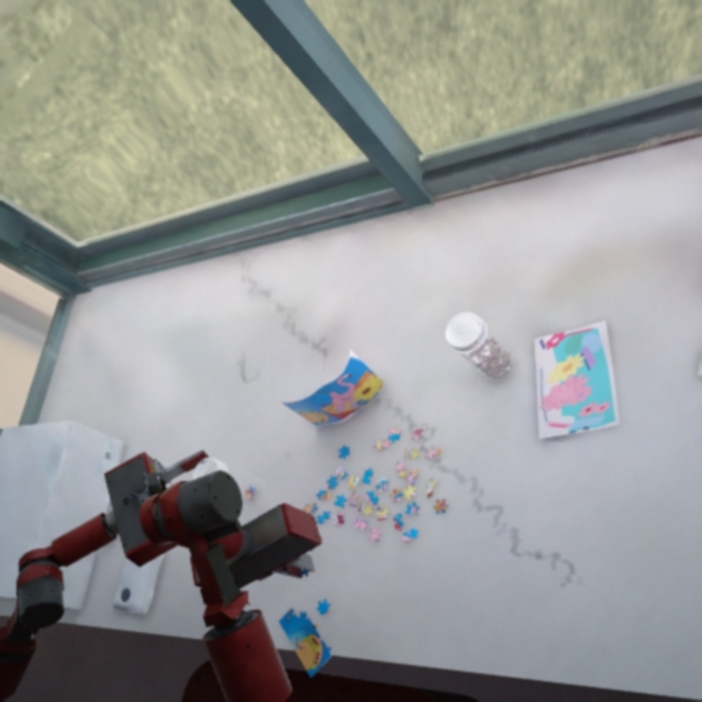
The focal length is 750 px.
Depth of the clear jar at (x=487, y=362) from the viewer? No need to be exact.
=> Approximately 1.04 meters
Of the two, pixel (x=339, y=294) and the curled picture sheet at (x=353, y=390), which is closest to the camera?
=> The curled picture sheet at (x=353, y=390)
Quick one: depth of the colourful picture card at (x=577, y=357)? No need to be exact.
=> Approximately 1.04 meters
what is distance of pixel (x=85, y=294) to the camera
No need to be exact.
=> Approximately 1.80 meters
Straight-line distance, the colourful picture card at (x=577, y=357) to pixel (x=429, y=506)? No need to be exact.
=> Approximately 0.30 meters
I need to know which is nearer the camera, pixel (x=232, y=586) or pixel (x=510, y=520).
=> Pixel (x=232, y=586)
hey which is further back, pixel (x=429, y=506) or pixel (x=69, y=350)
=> Pixel (x=69, y=350)
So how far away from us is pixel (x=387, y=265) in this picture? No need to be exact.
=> Approximately 1.31 meters
